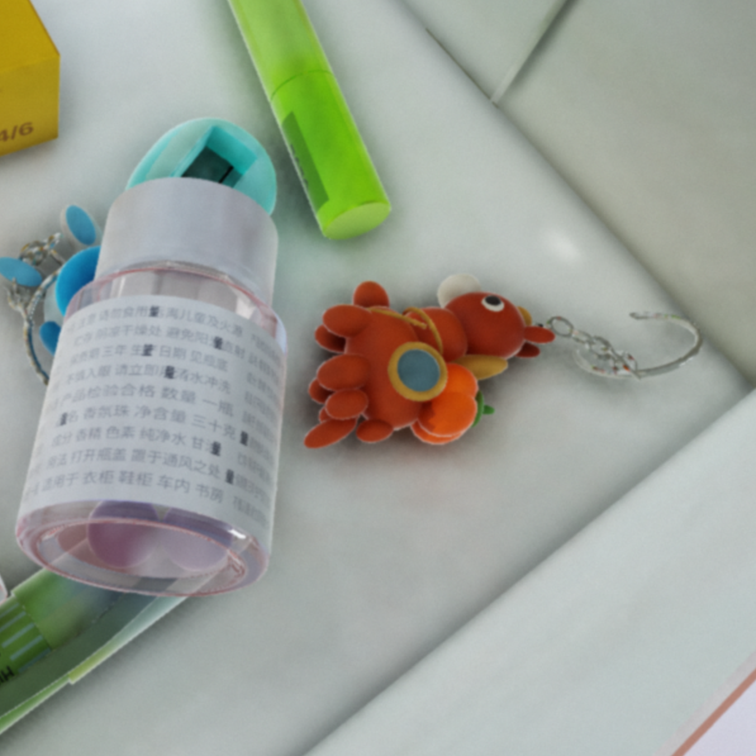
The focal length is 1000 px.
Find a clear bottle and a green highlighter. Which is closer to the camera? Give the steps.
Clear bottle: pixel (142, 365), depth ≈ 14.8 cm
Green highlighter: pixel (288, 69), depth ≈ 22.9 cm
Comparison: 14.8 < 22.9
Closer to the camera: clear bottle
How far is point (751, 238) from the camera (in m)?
0.22
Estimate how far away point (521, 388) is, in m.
0.23
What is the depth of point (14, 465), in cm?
19.4
